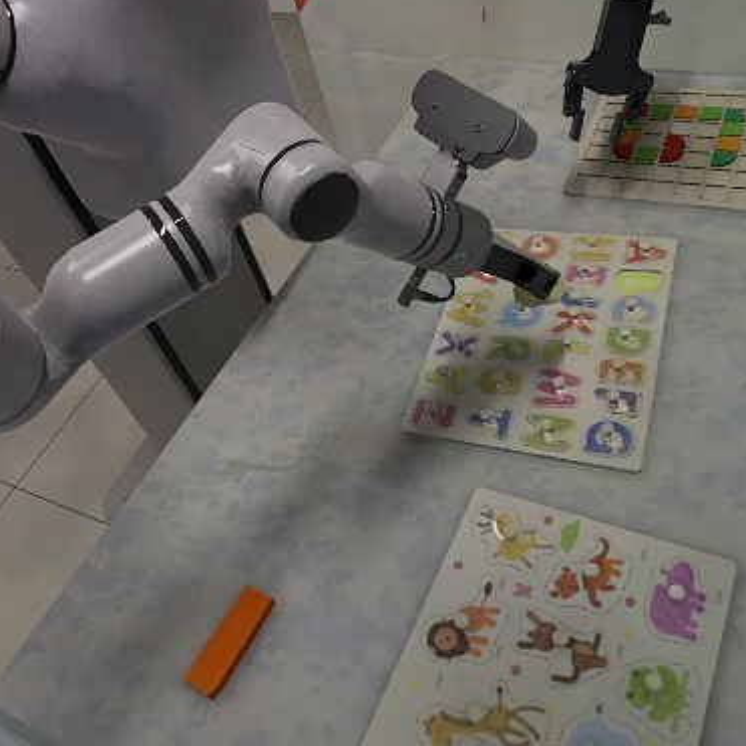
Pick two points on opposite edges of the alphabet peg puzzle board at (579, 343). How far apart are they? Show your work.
Actual span ≈ 22.7 cm
Edge pixels: (440, 319), (659, 357)
Apparent span = √((659 − 440)² + (357 − 319)²) = 222 px
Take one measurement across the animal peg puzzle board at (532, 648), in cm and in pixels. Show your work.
Actual span ≈ 22.1 cm
Edge pixels: (419, 615), (707, 700)
Apparent span = √((707 − 419)² + (700 − 615)²) = 300 px
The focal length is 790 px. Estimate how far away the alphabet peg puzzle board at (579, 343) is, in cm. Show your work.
Depth = focal length × actual span / apparent span = 790 × 22.7 / 222 = 80.8 cm
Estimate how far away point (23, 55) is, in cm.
55.7
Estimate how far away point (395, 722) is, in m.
0.61
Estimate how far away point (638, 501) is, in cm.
68.4
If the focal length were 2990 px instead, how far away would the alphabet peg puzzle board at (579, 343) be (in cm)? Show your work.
Depth = focal length × actual span / apparent span = 2990 × 22.7 / 222 = 305.7 cm
